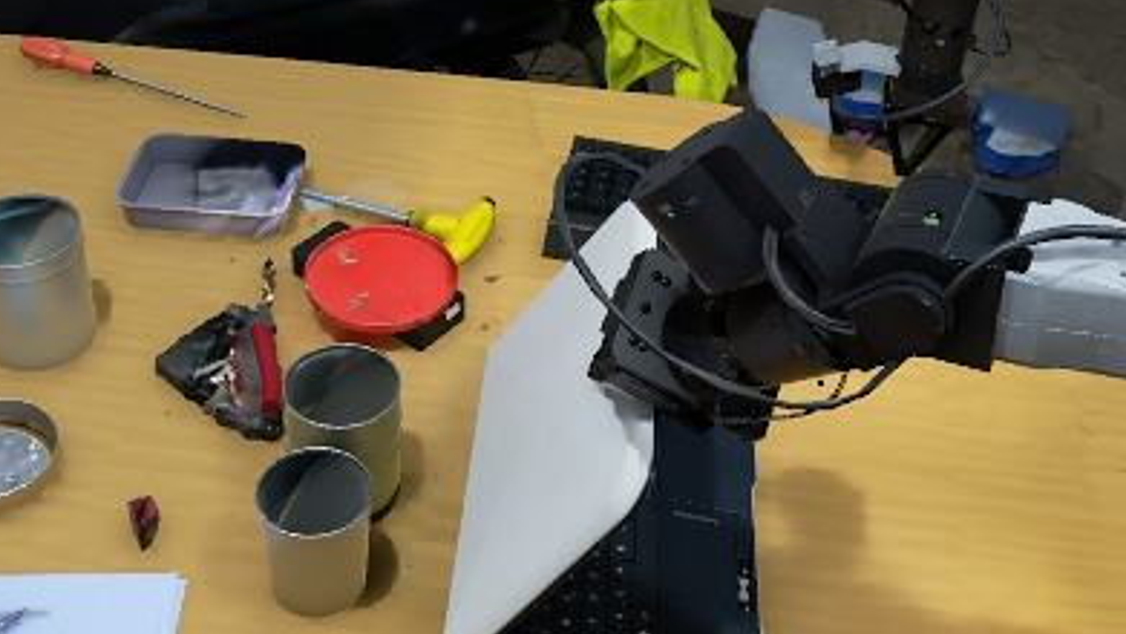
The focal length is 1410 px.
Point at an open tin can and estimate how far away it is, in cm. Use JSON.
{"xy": [306, 560], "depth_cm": 84.8}
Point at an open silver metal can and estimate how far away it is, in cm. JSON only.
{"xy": [33, 266], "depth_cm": 97.6}
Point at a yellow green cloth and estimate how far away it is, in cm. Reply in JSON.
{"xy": [649, 24], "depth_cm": 192.0}
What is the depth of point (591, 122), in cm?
135.3
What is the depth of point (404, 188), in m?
1.245
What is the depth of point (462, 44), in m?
2.075
